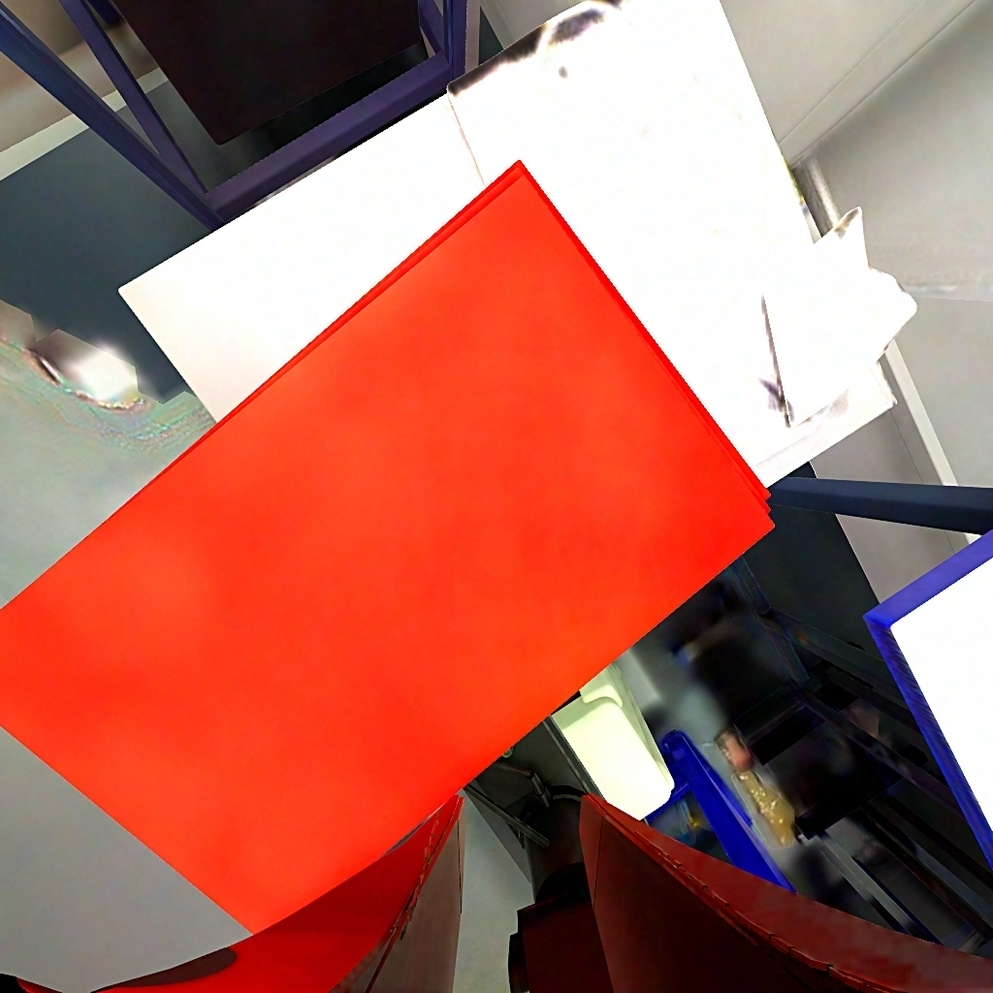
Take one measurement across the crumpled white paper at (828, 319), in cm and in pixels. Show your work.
Physical size ≈ 13.7 cm
Endpoints: (784, 269), (870, 367)
Size in pixels = sqrt((870 - 784)^2 + (367 - 269)^2) = 130 px
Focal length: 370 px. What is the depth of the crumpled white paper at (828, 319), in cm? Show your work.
Depth = focal length * physical size / size in pixels = 370 * 13.7 / 130 = 39.0 cm
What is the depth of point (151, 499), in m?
0.177
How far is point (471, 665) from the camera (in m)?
0.201
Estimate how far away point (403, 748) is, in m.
0.202
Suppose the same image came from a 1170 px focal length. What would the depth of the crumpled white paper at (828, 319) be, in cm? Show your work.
Depth = focal length * physical size / size in pixels = 1170 * 13.7 / 130 = 123.3 cm
